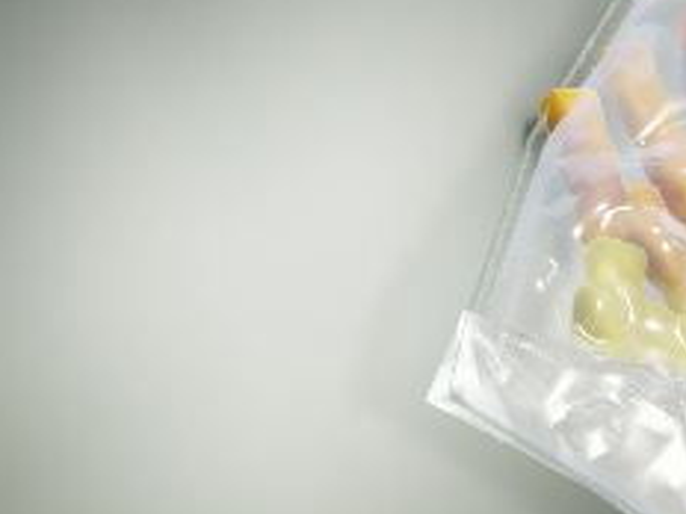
the clear plastic packet at x=610, y=329 depth: 32.0 cm
camera-to-point at x=158, y=329 distance: 31.1 cm
estimated depth of the point at x=178, y=480: 30.1 cm
depth at the point at x=317, y=376: 31.7 cm
camera-to-point at x=51, y=290 distance: 30.7 cm
proximity winner the point at x=90, y=326 vs the point at x=542, y=54: the point at x=90, y=326
depth at the point at x=447, y=441: 32.1 cm
d(the point at x=447, y=441, the clear plastic packet at x=610, y=329): 3.5 cm
